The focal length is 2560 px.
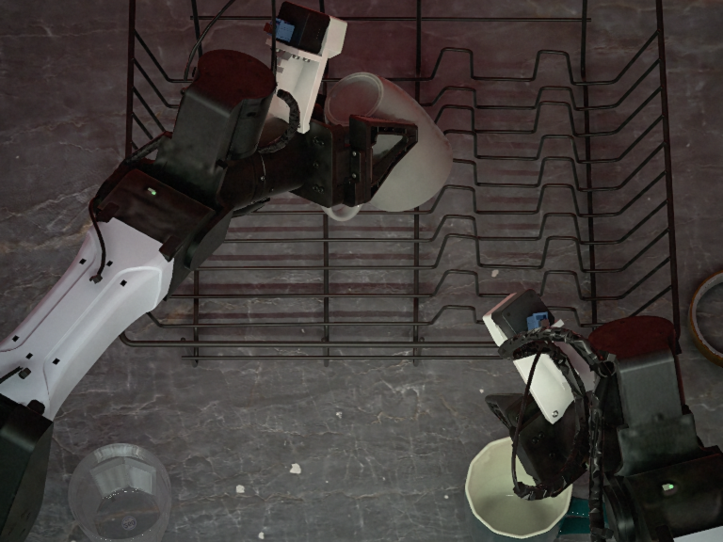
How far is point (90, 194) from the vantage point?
7.233 ft

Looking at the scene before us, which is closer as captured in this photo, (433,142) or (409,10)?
(433,142)

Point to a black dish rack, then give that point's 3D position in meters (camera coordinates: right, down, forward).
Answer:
(196, 325), at (-0.138, 0.045, 2.133)

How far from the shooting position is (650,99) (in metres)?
2.13

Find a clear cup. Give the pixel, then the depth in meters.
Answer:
(114,489), 2.089 meters

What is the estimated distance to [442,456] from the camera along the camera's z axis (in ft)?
6.95

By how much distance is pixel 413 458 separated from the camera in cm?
211.7

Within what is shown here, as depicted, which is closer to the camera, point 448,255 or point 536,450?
point 536,450

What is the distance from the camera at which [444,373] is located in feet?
7.04

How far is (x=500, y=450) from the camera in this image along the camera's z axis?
6.635 ft

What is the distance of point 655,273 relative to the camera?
217.7 cm

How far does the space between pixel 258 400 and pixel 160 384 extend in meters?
0.08

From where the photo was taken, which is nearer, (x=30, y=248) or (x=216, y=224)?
(x=216, y=224)

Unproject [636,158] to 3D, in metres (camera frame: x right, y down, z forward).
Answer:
(0.239, -0.098, 2.216)

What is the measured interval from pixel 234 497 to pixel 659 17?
21.02 inches

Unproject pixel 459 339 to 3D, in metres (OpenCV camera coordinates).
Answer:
(0.083, 0.058, 2.156)

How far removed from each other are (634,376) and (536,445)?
14.4 cm

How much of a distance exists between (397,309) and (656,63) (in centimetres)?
30.0

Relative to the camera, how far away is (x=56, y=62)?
7.386ft
